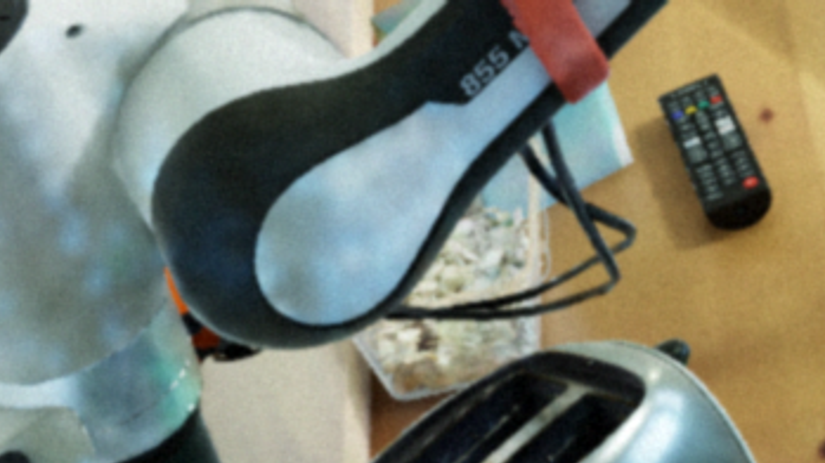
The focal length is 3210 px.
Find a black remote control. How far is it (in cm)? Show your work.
Location: (715, 183)
Endpoints: (685, 169), (748, 142)
Size in pixels = √((748 - 685)² + (169 - 142)²) = 69 px
Actual size ≈ 4.4 cm
Depth = focal length · actual size / size in pixels = 3210 · 4.4 / 69 = 204.7 cm
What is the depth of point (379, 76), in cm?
112.0
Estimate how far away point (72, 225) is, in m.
1.18
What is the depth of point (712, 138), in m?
2.08
